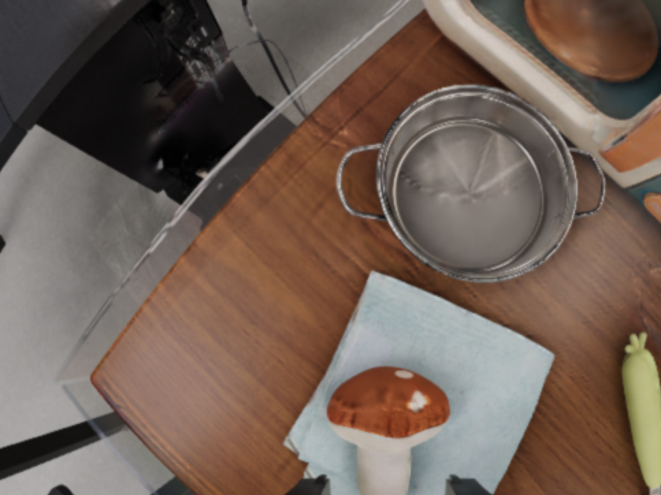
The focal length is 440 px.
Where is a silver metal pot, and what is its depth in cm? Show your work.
Pixel: (471, 192)
Edge pixels: (394, 120), (554, 251)
Size in the image = sqrt((554 - 394)^2 + (251 - 120)^2) = 207 px
Real size ≈ 10.2 cm
Distance = focal length * real size / size in the image = 440 * 10.2 / 207 = 21.7 cm
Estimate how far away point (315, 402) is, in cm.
21.4
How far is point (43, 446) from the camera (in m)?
0.56
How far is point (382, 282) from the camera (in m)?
0.22
